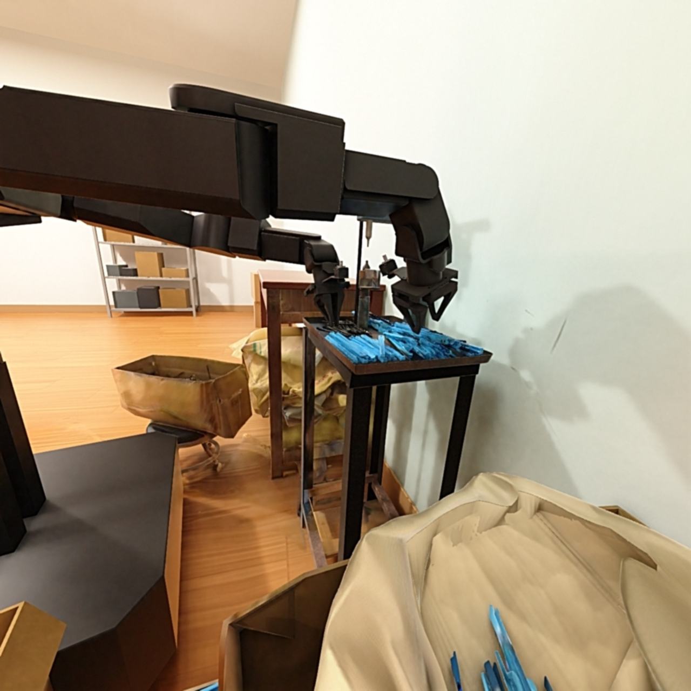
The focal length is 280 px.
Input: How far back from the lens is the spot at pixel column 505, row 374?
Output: Approximately 55.1 cm.
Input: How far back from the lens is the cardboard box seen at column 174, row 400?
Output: Approximately 101.3 cm.
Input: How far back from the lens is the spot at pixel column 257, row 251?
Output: Approximately 73.0 cm.
